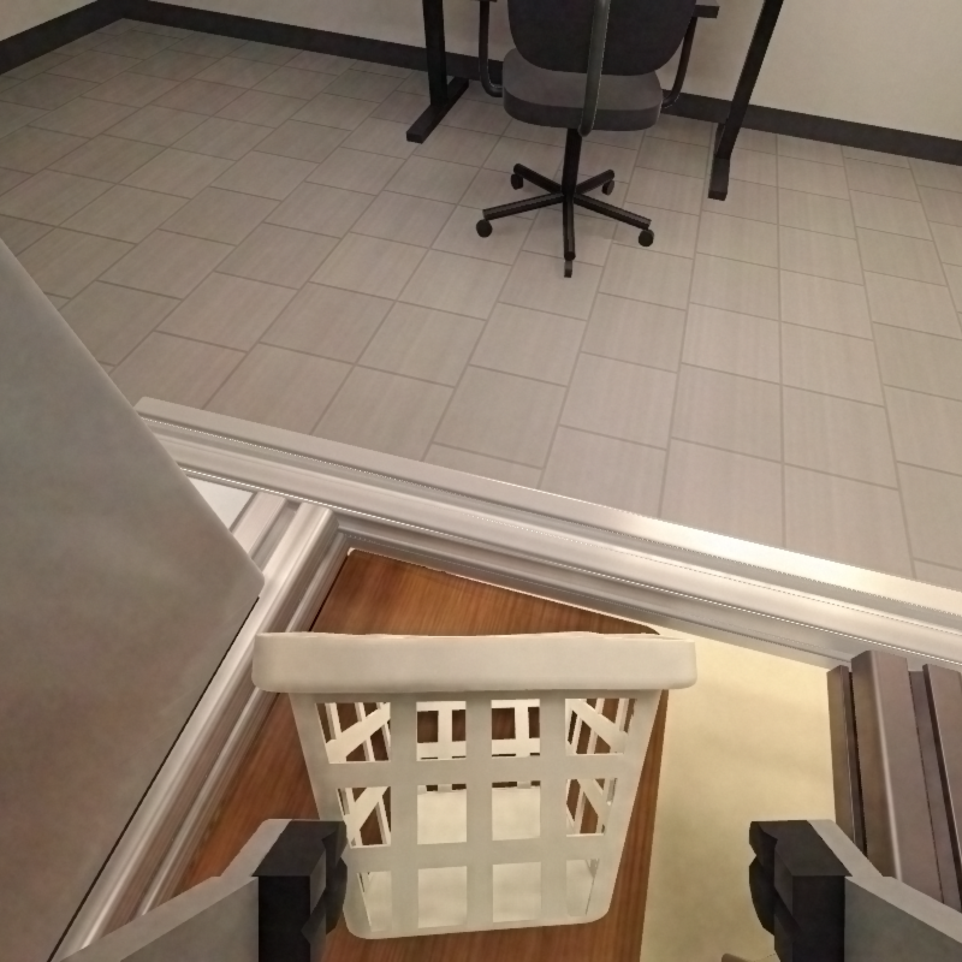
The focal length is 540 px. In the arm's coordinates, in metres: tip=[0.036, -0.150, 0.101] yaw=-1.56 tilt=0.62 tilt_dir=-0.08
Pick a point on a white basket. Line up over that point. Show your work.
White basket: at (482, 870)
Spot straight below the gripper: (539, 851)
Offset right in the image ≈ -0.013 m
Offset up in the image ≈ -0.003 m
Image right, in the arm's axes = (cos(yaw), sin(yaw)) = (cos(-1.56), sin(-1.56)) = (0.011, -1.000)
Image up, in the arm's axes = (-sin(yaw), cos(yaw)) = (1.000, 0.011)
Move = offset right × image right + offset up × image up = -0.013 × (0.011, -1.000) + (-0.003) × (1.000, 0.011) = (-0.003, 0.013) m
Goal = tip + move = (0.036, -0.150) + (-0.003, 0.013) = (0.033, -0.137) m
Length of the move = √((-0.003)² + 0.013²) = 0.013 m
Already lined up (within 0.02 m)? 0.013 < 0.02, so yes
